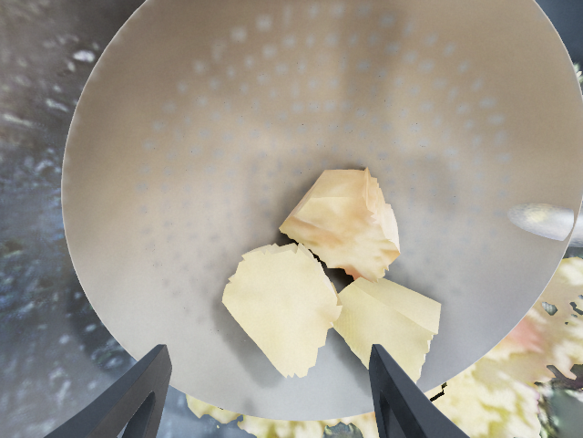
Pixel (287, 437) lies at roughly 27.4 centimeters from the camera.
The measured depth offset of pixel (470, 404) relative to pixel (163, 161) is 9.3 centimeters.
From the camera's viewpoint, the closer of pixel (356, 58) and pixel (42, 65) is pixel (356, 58).
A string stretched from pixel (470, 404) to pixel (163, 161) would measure 31.5 centimeters.
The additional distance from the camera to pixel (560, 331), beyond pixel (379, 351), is 16.1 centimeters.
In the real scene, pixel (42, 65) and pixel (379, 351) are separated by 30.0 centimeters, point to point.
